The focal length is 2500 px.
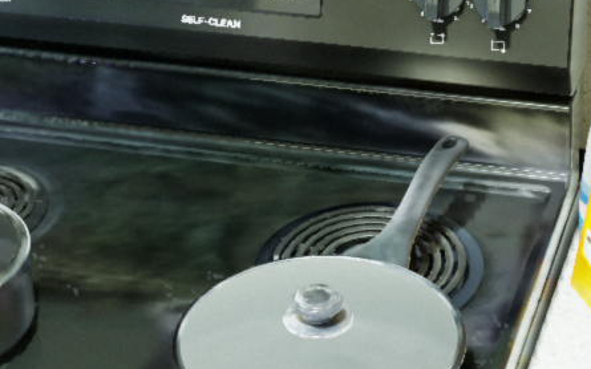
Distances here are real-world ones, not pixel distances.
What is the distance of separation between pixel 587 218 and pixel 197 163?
441 millimetres

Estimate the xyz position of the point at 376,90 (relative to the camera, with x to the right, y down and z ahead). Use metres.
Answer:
(0.084, -0.097, 2.599)

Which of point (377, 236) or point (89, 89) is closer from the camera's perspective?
point (377, 236)

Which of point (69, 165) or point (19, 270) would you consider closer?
point (19, 270)

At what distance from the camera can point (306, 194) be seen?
2609 mm

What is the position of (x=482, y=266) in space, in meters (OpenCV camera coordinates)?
(0.185, 0.081, 2.477)

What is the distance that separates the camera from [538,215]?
2553mm

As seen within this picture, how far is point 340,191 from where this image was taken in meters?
2.609

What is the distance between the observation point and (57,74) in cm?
270.3

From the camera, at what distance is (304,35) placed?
2565 mm

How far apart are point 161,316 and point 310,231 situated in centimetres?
18.7

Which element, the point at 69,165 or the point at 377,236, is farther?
the point at 69,165

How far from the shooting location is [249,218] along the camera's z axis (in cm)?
257.8

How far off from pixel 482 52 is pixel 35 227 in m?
0.494

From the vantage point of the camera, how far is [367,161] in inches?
103.78

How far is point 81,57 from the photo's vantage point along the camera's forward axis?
2685mm

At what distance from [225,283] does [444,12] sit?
14.63 inches
